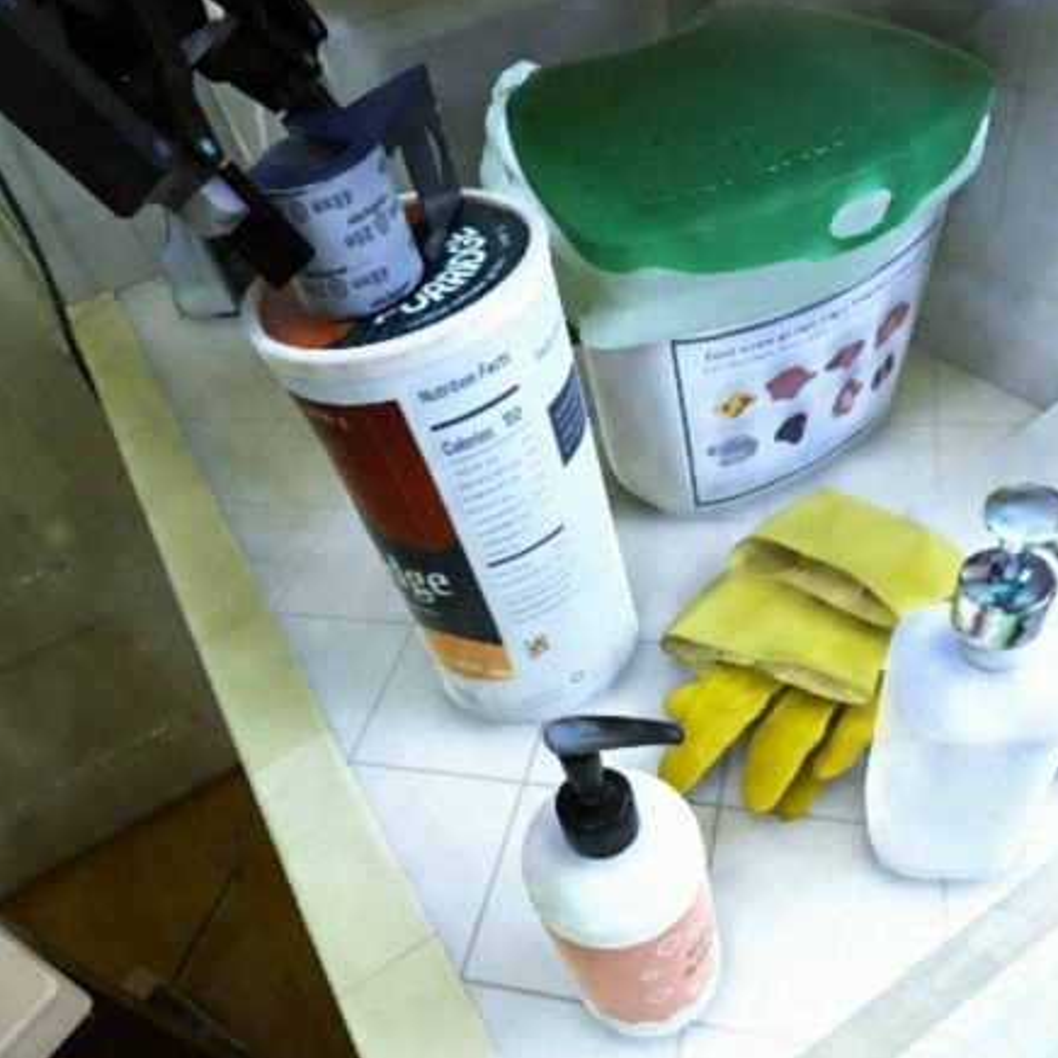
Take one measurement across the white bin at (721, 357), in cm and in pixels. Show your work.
Real size ≈ 26.7 cm
Opposite edges: (686, 19), (875, 423)
Size in pixels = √((875 − 686)² + (423 − 19)²) = 446 px
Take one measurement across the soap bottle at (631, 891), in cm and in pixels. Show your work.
Real size ≈ 6.3 cm
Opposite edges: (533, 907), (708, 879)
Size in pixels = √((708 − 533)² + (907 − 879)²) = 177 px
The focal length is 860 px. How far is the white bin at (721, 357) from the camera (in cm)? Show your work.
Depth = focal length × real size / size in pixels = 860 × 26.7 / 446 = 51.5 cm
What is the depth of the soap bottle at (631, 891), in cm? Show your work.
Depth = focal length × real size / size in pixels = 860 × 6.3 / 177 = 30.6 cm
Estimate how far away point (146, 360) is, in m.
0.859
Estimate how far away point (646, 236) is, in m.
0.409
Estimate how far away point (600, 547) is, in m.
0.444
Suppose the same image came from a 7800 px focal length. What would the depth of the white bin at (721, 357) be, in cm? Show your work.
Depth = focal length × real size / size in pixels = 7800 × 26.7 / 446 = 467.0 cm
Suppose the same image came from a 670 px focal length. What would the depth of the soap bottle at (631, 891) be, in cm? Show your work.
Depth = focal length × real size / size in pixels = 670 × 6.3 / 177 = 23.8 cm
